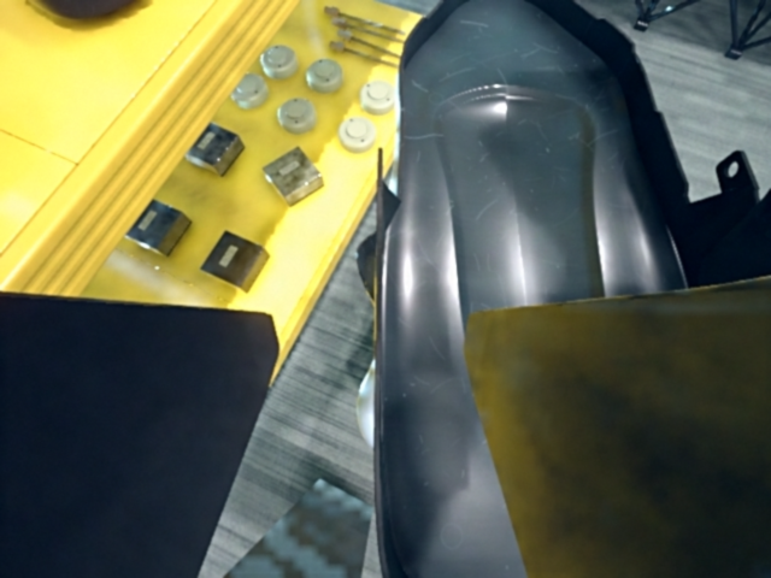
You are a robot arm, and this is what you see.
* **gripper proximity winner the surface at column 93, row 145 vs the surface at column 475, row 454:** surface at column 475, row 454
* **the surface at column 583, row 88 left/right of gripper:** right
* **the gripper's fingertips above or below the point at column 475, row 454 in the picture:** above
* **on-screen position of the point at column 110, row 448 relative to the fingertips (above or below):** below
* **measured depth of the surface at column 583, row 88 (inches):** 8
